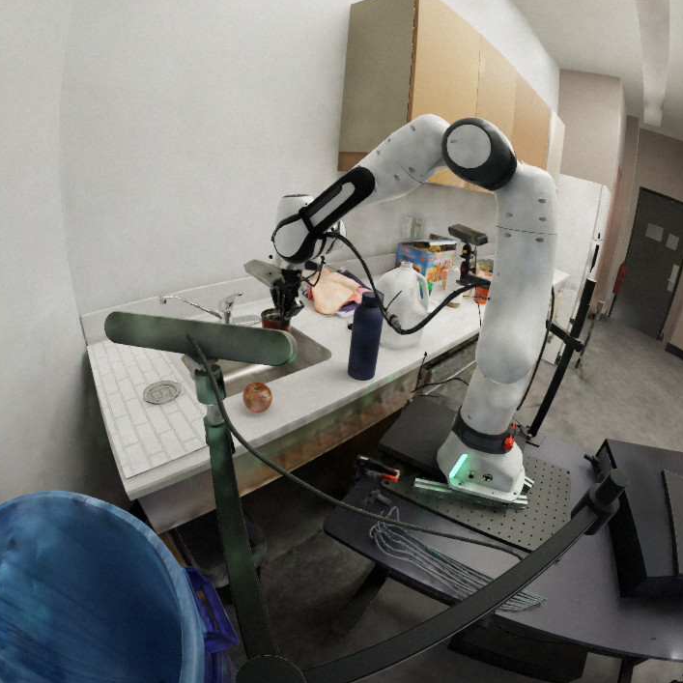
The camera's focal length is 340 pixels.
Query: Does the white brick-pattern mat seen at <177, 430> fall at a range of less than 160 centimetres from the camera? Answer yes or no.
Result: yes
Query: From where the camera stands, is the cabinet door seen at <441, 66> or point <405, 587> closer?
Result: the cabinet door seen at <441, 66>
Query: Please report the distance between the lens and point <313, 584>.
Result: about 110.7 centimetres
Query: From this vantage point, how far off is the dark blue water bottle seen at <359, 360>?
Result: about 83.6 centimetres
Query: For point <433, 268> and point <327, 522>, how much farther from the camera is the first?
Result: about 101.0 centimetres
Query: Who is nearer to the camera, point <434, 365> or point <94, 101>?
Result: point <94, 101>
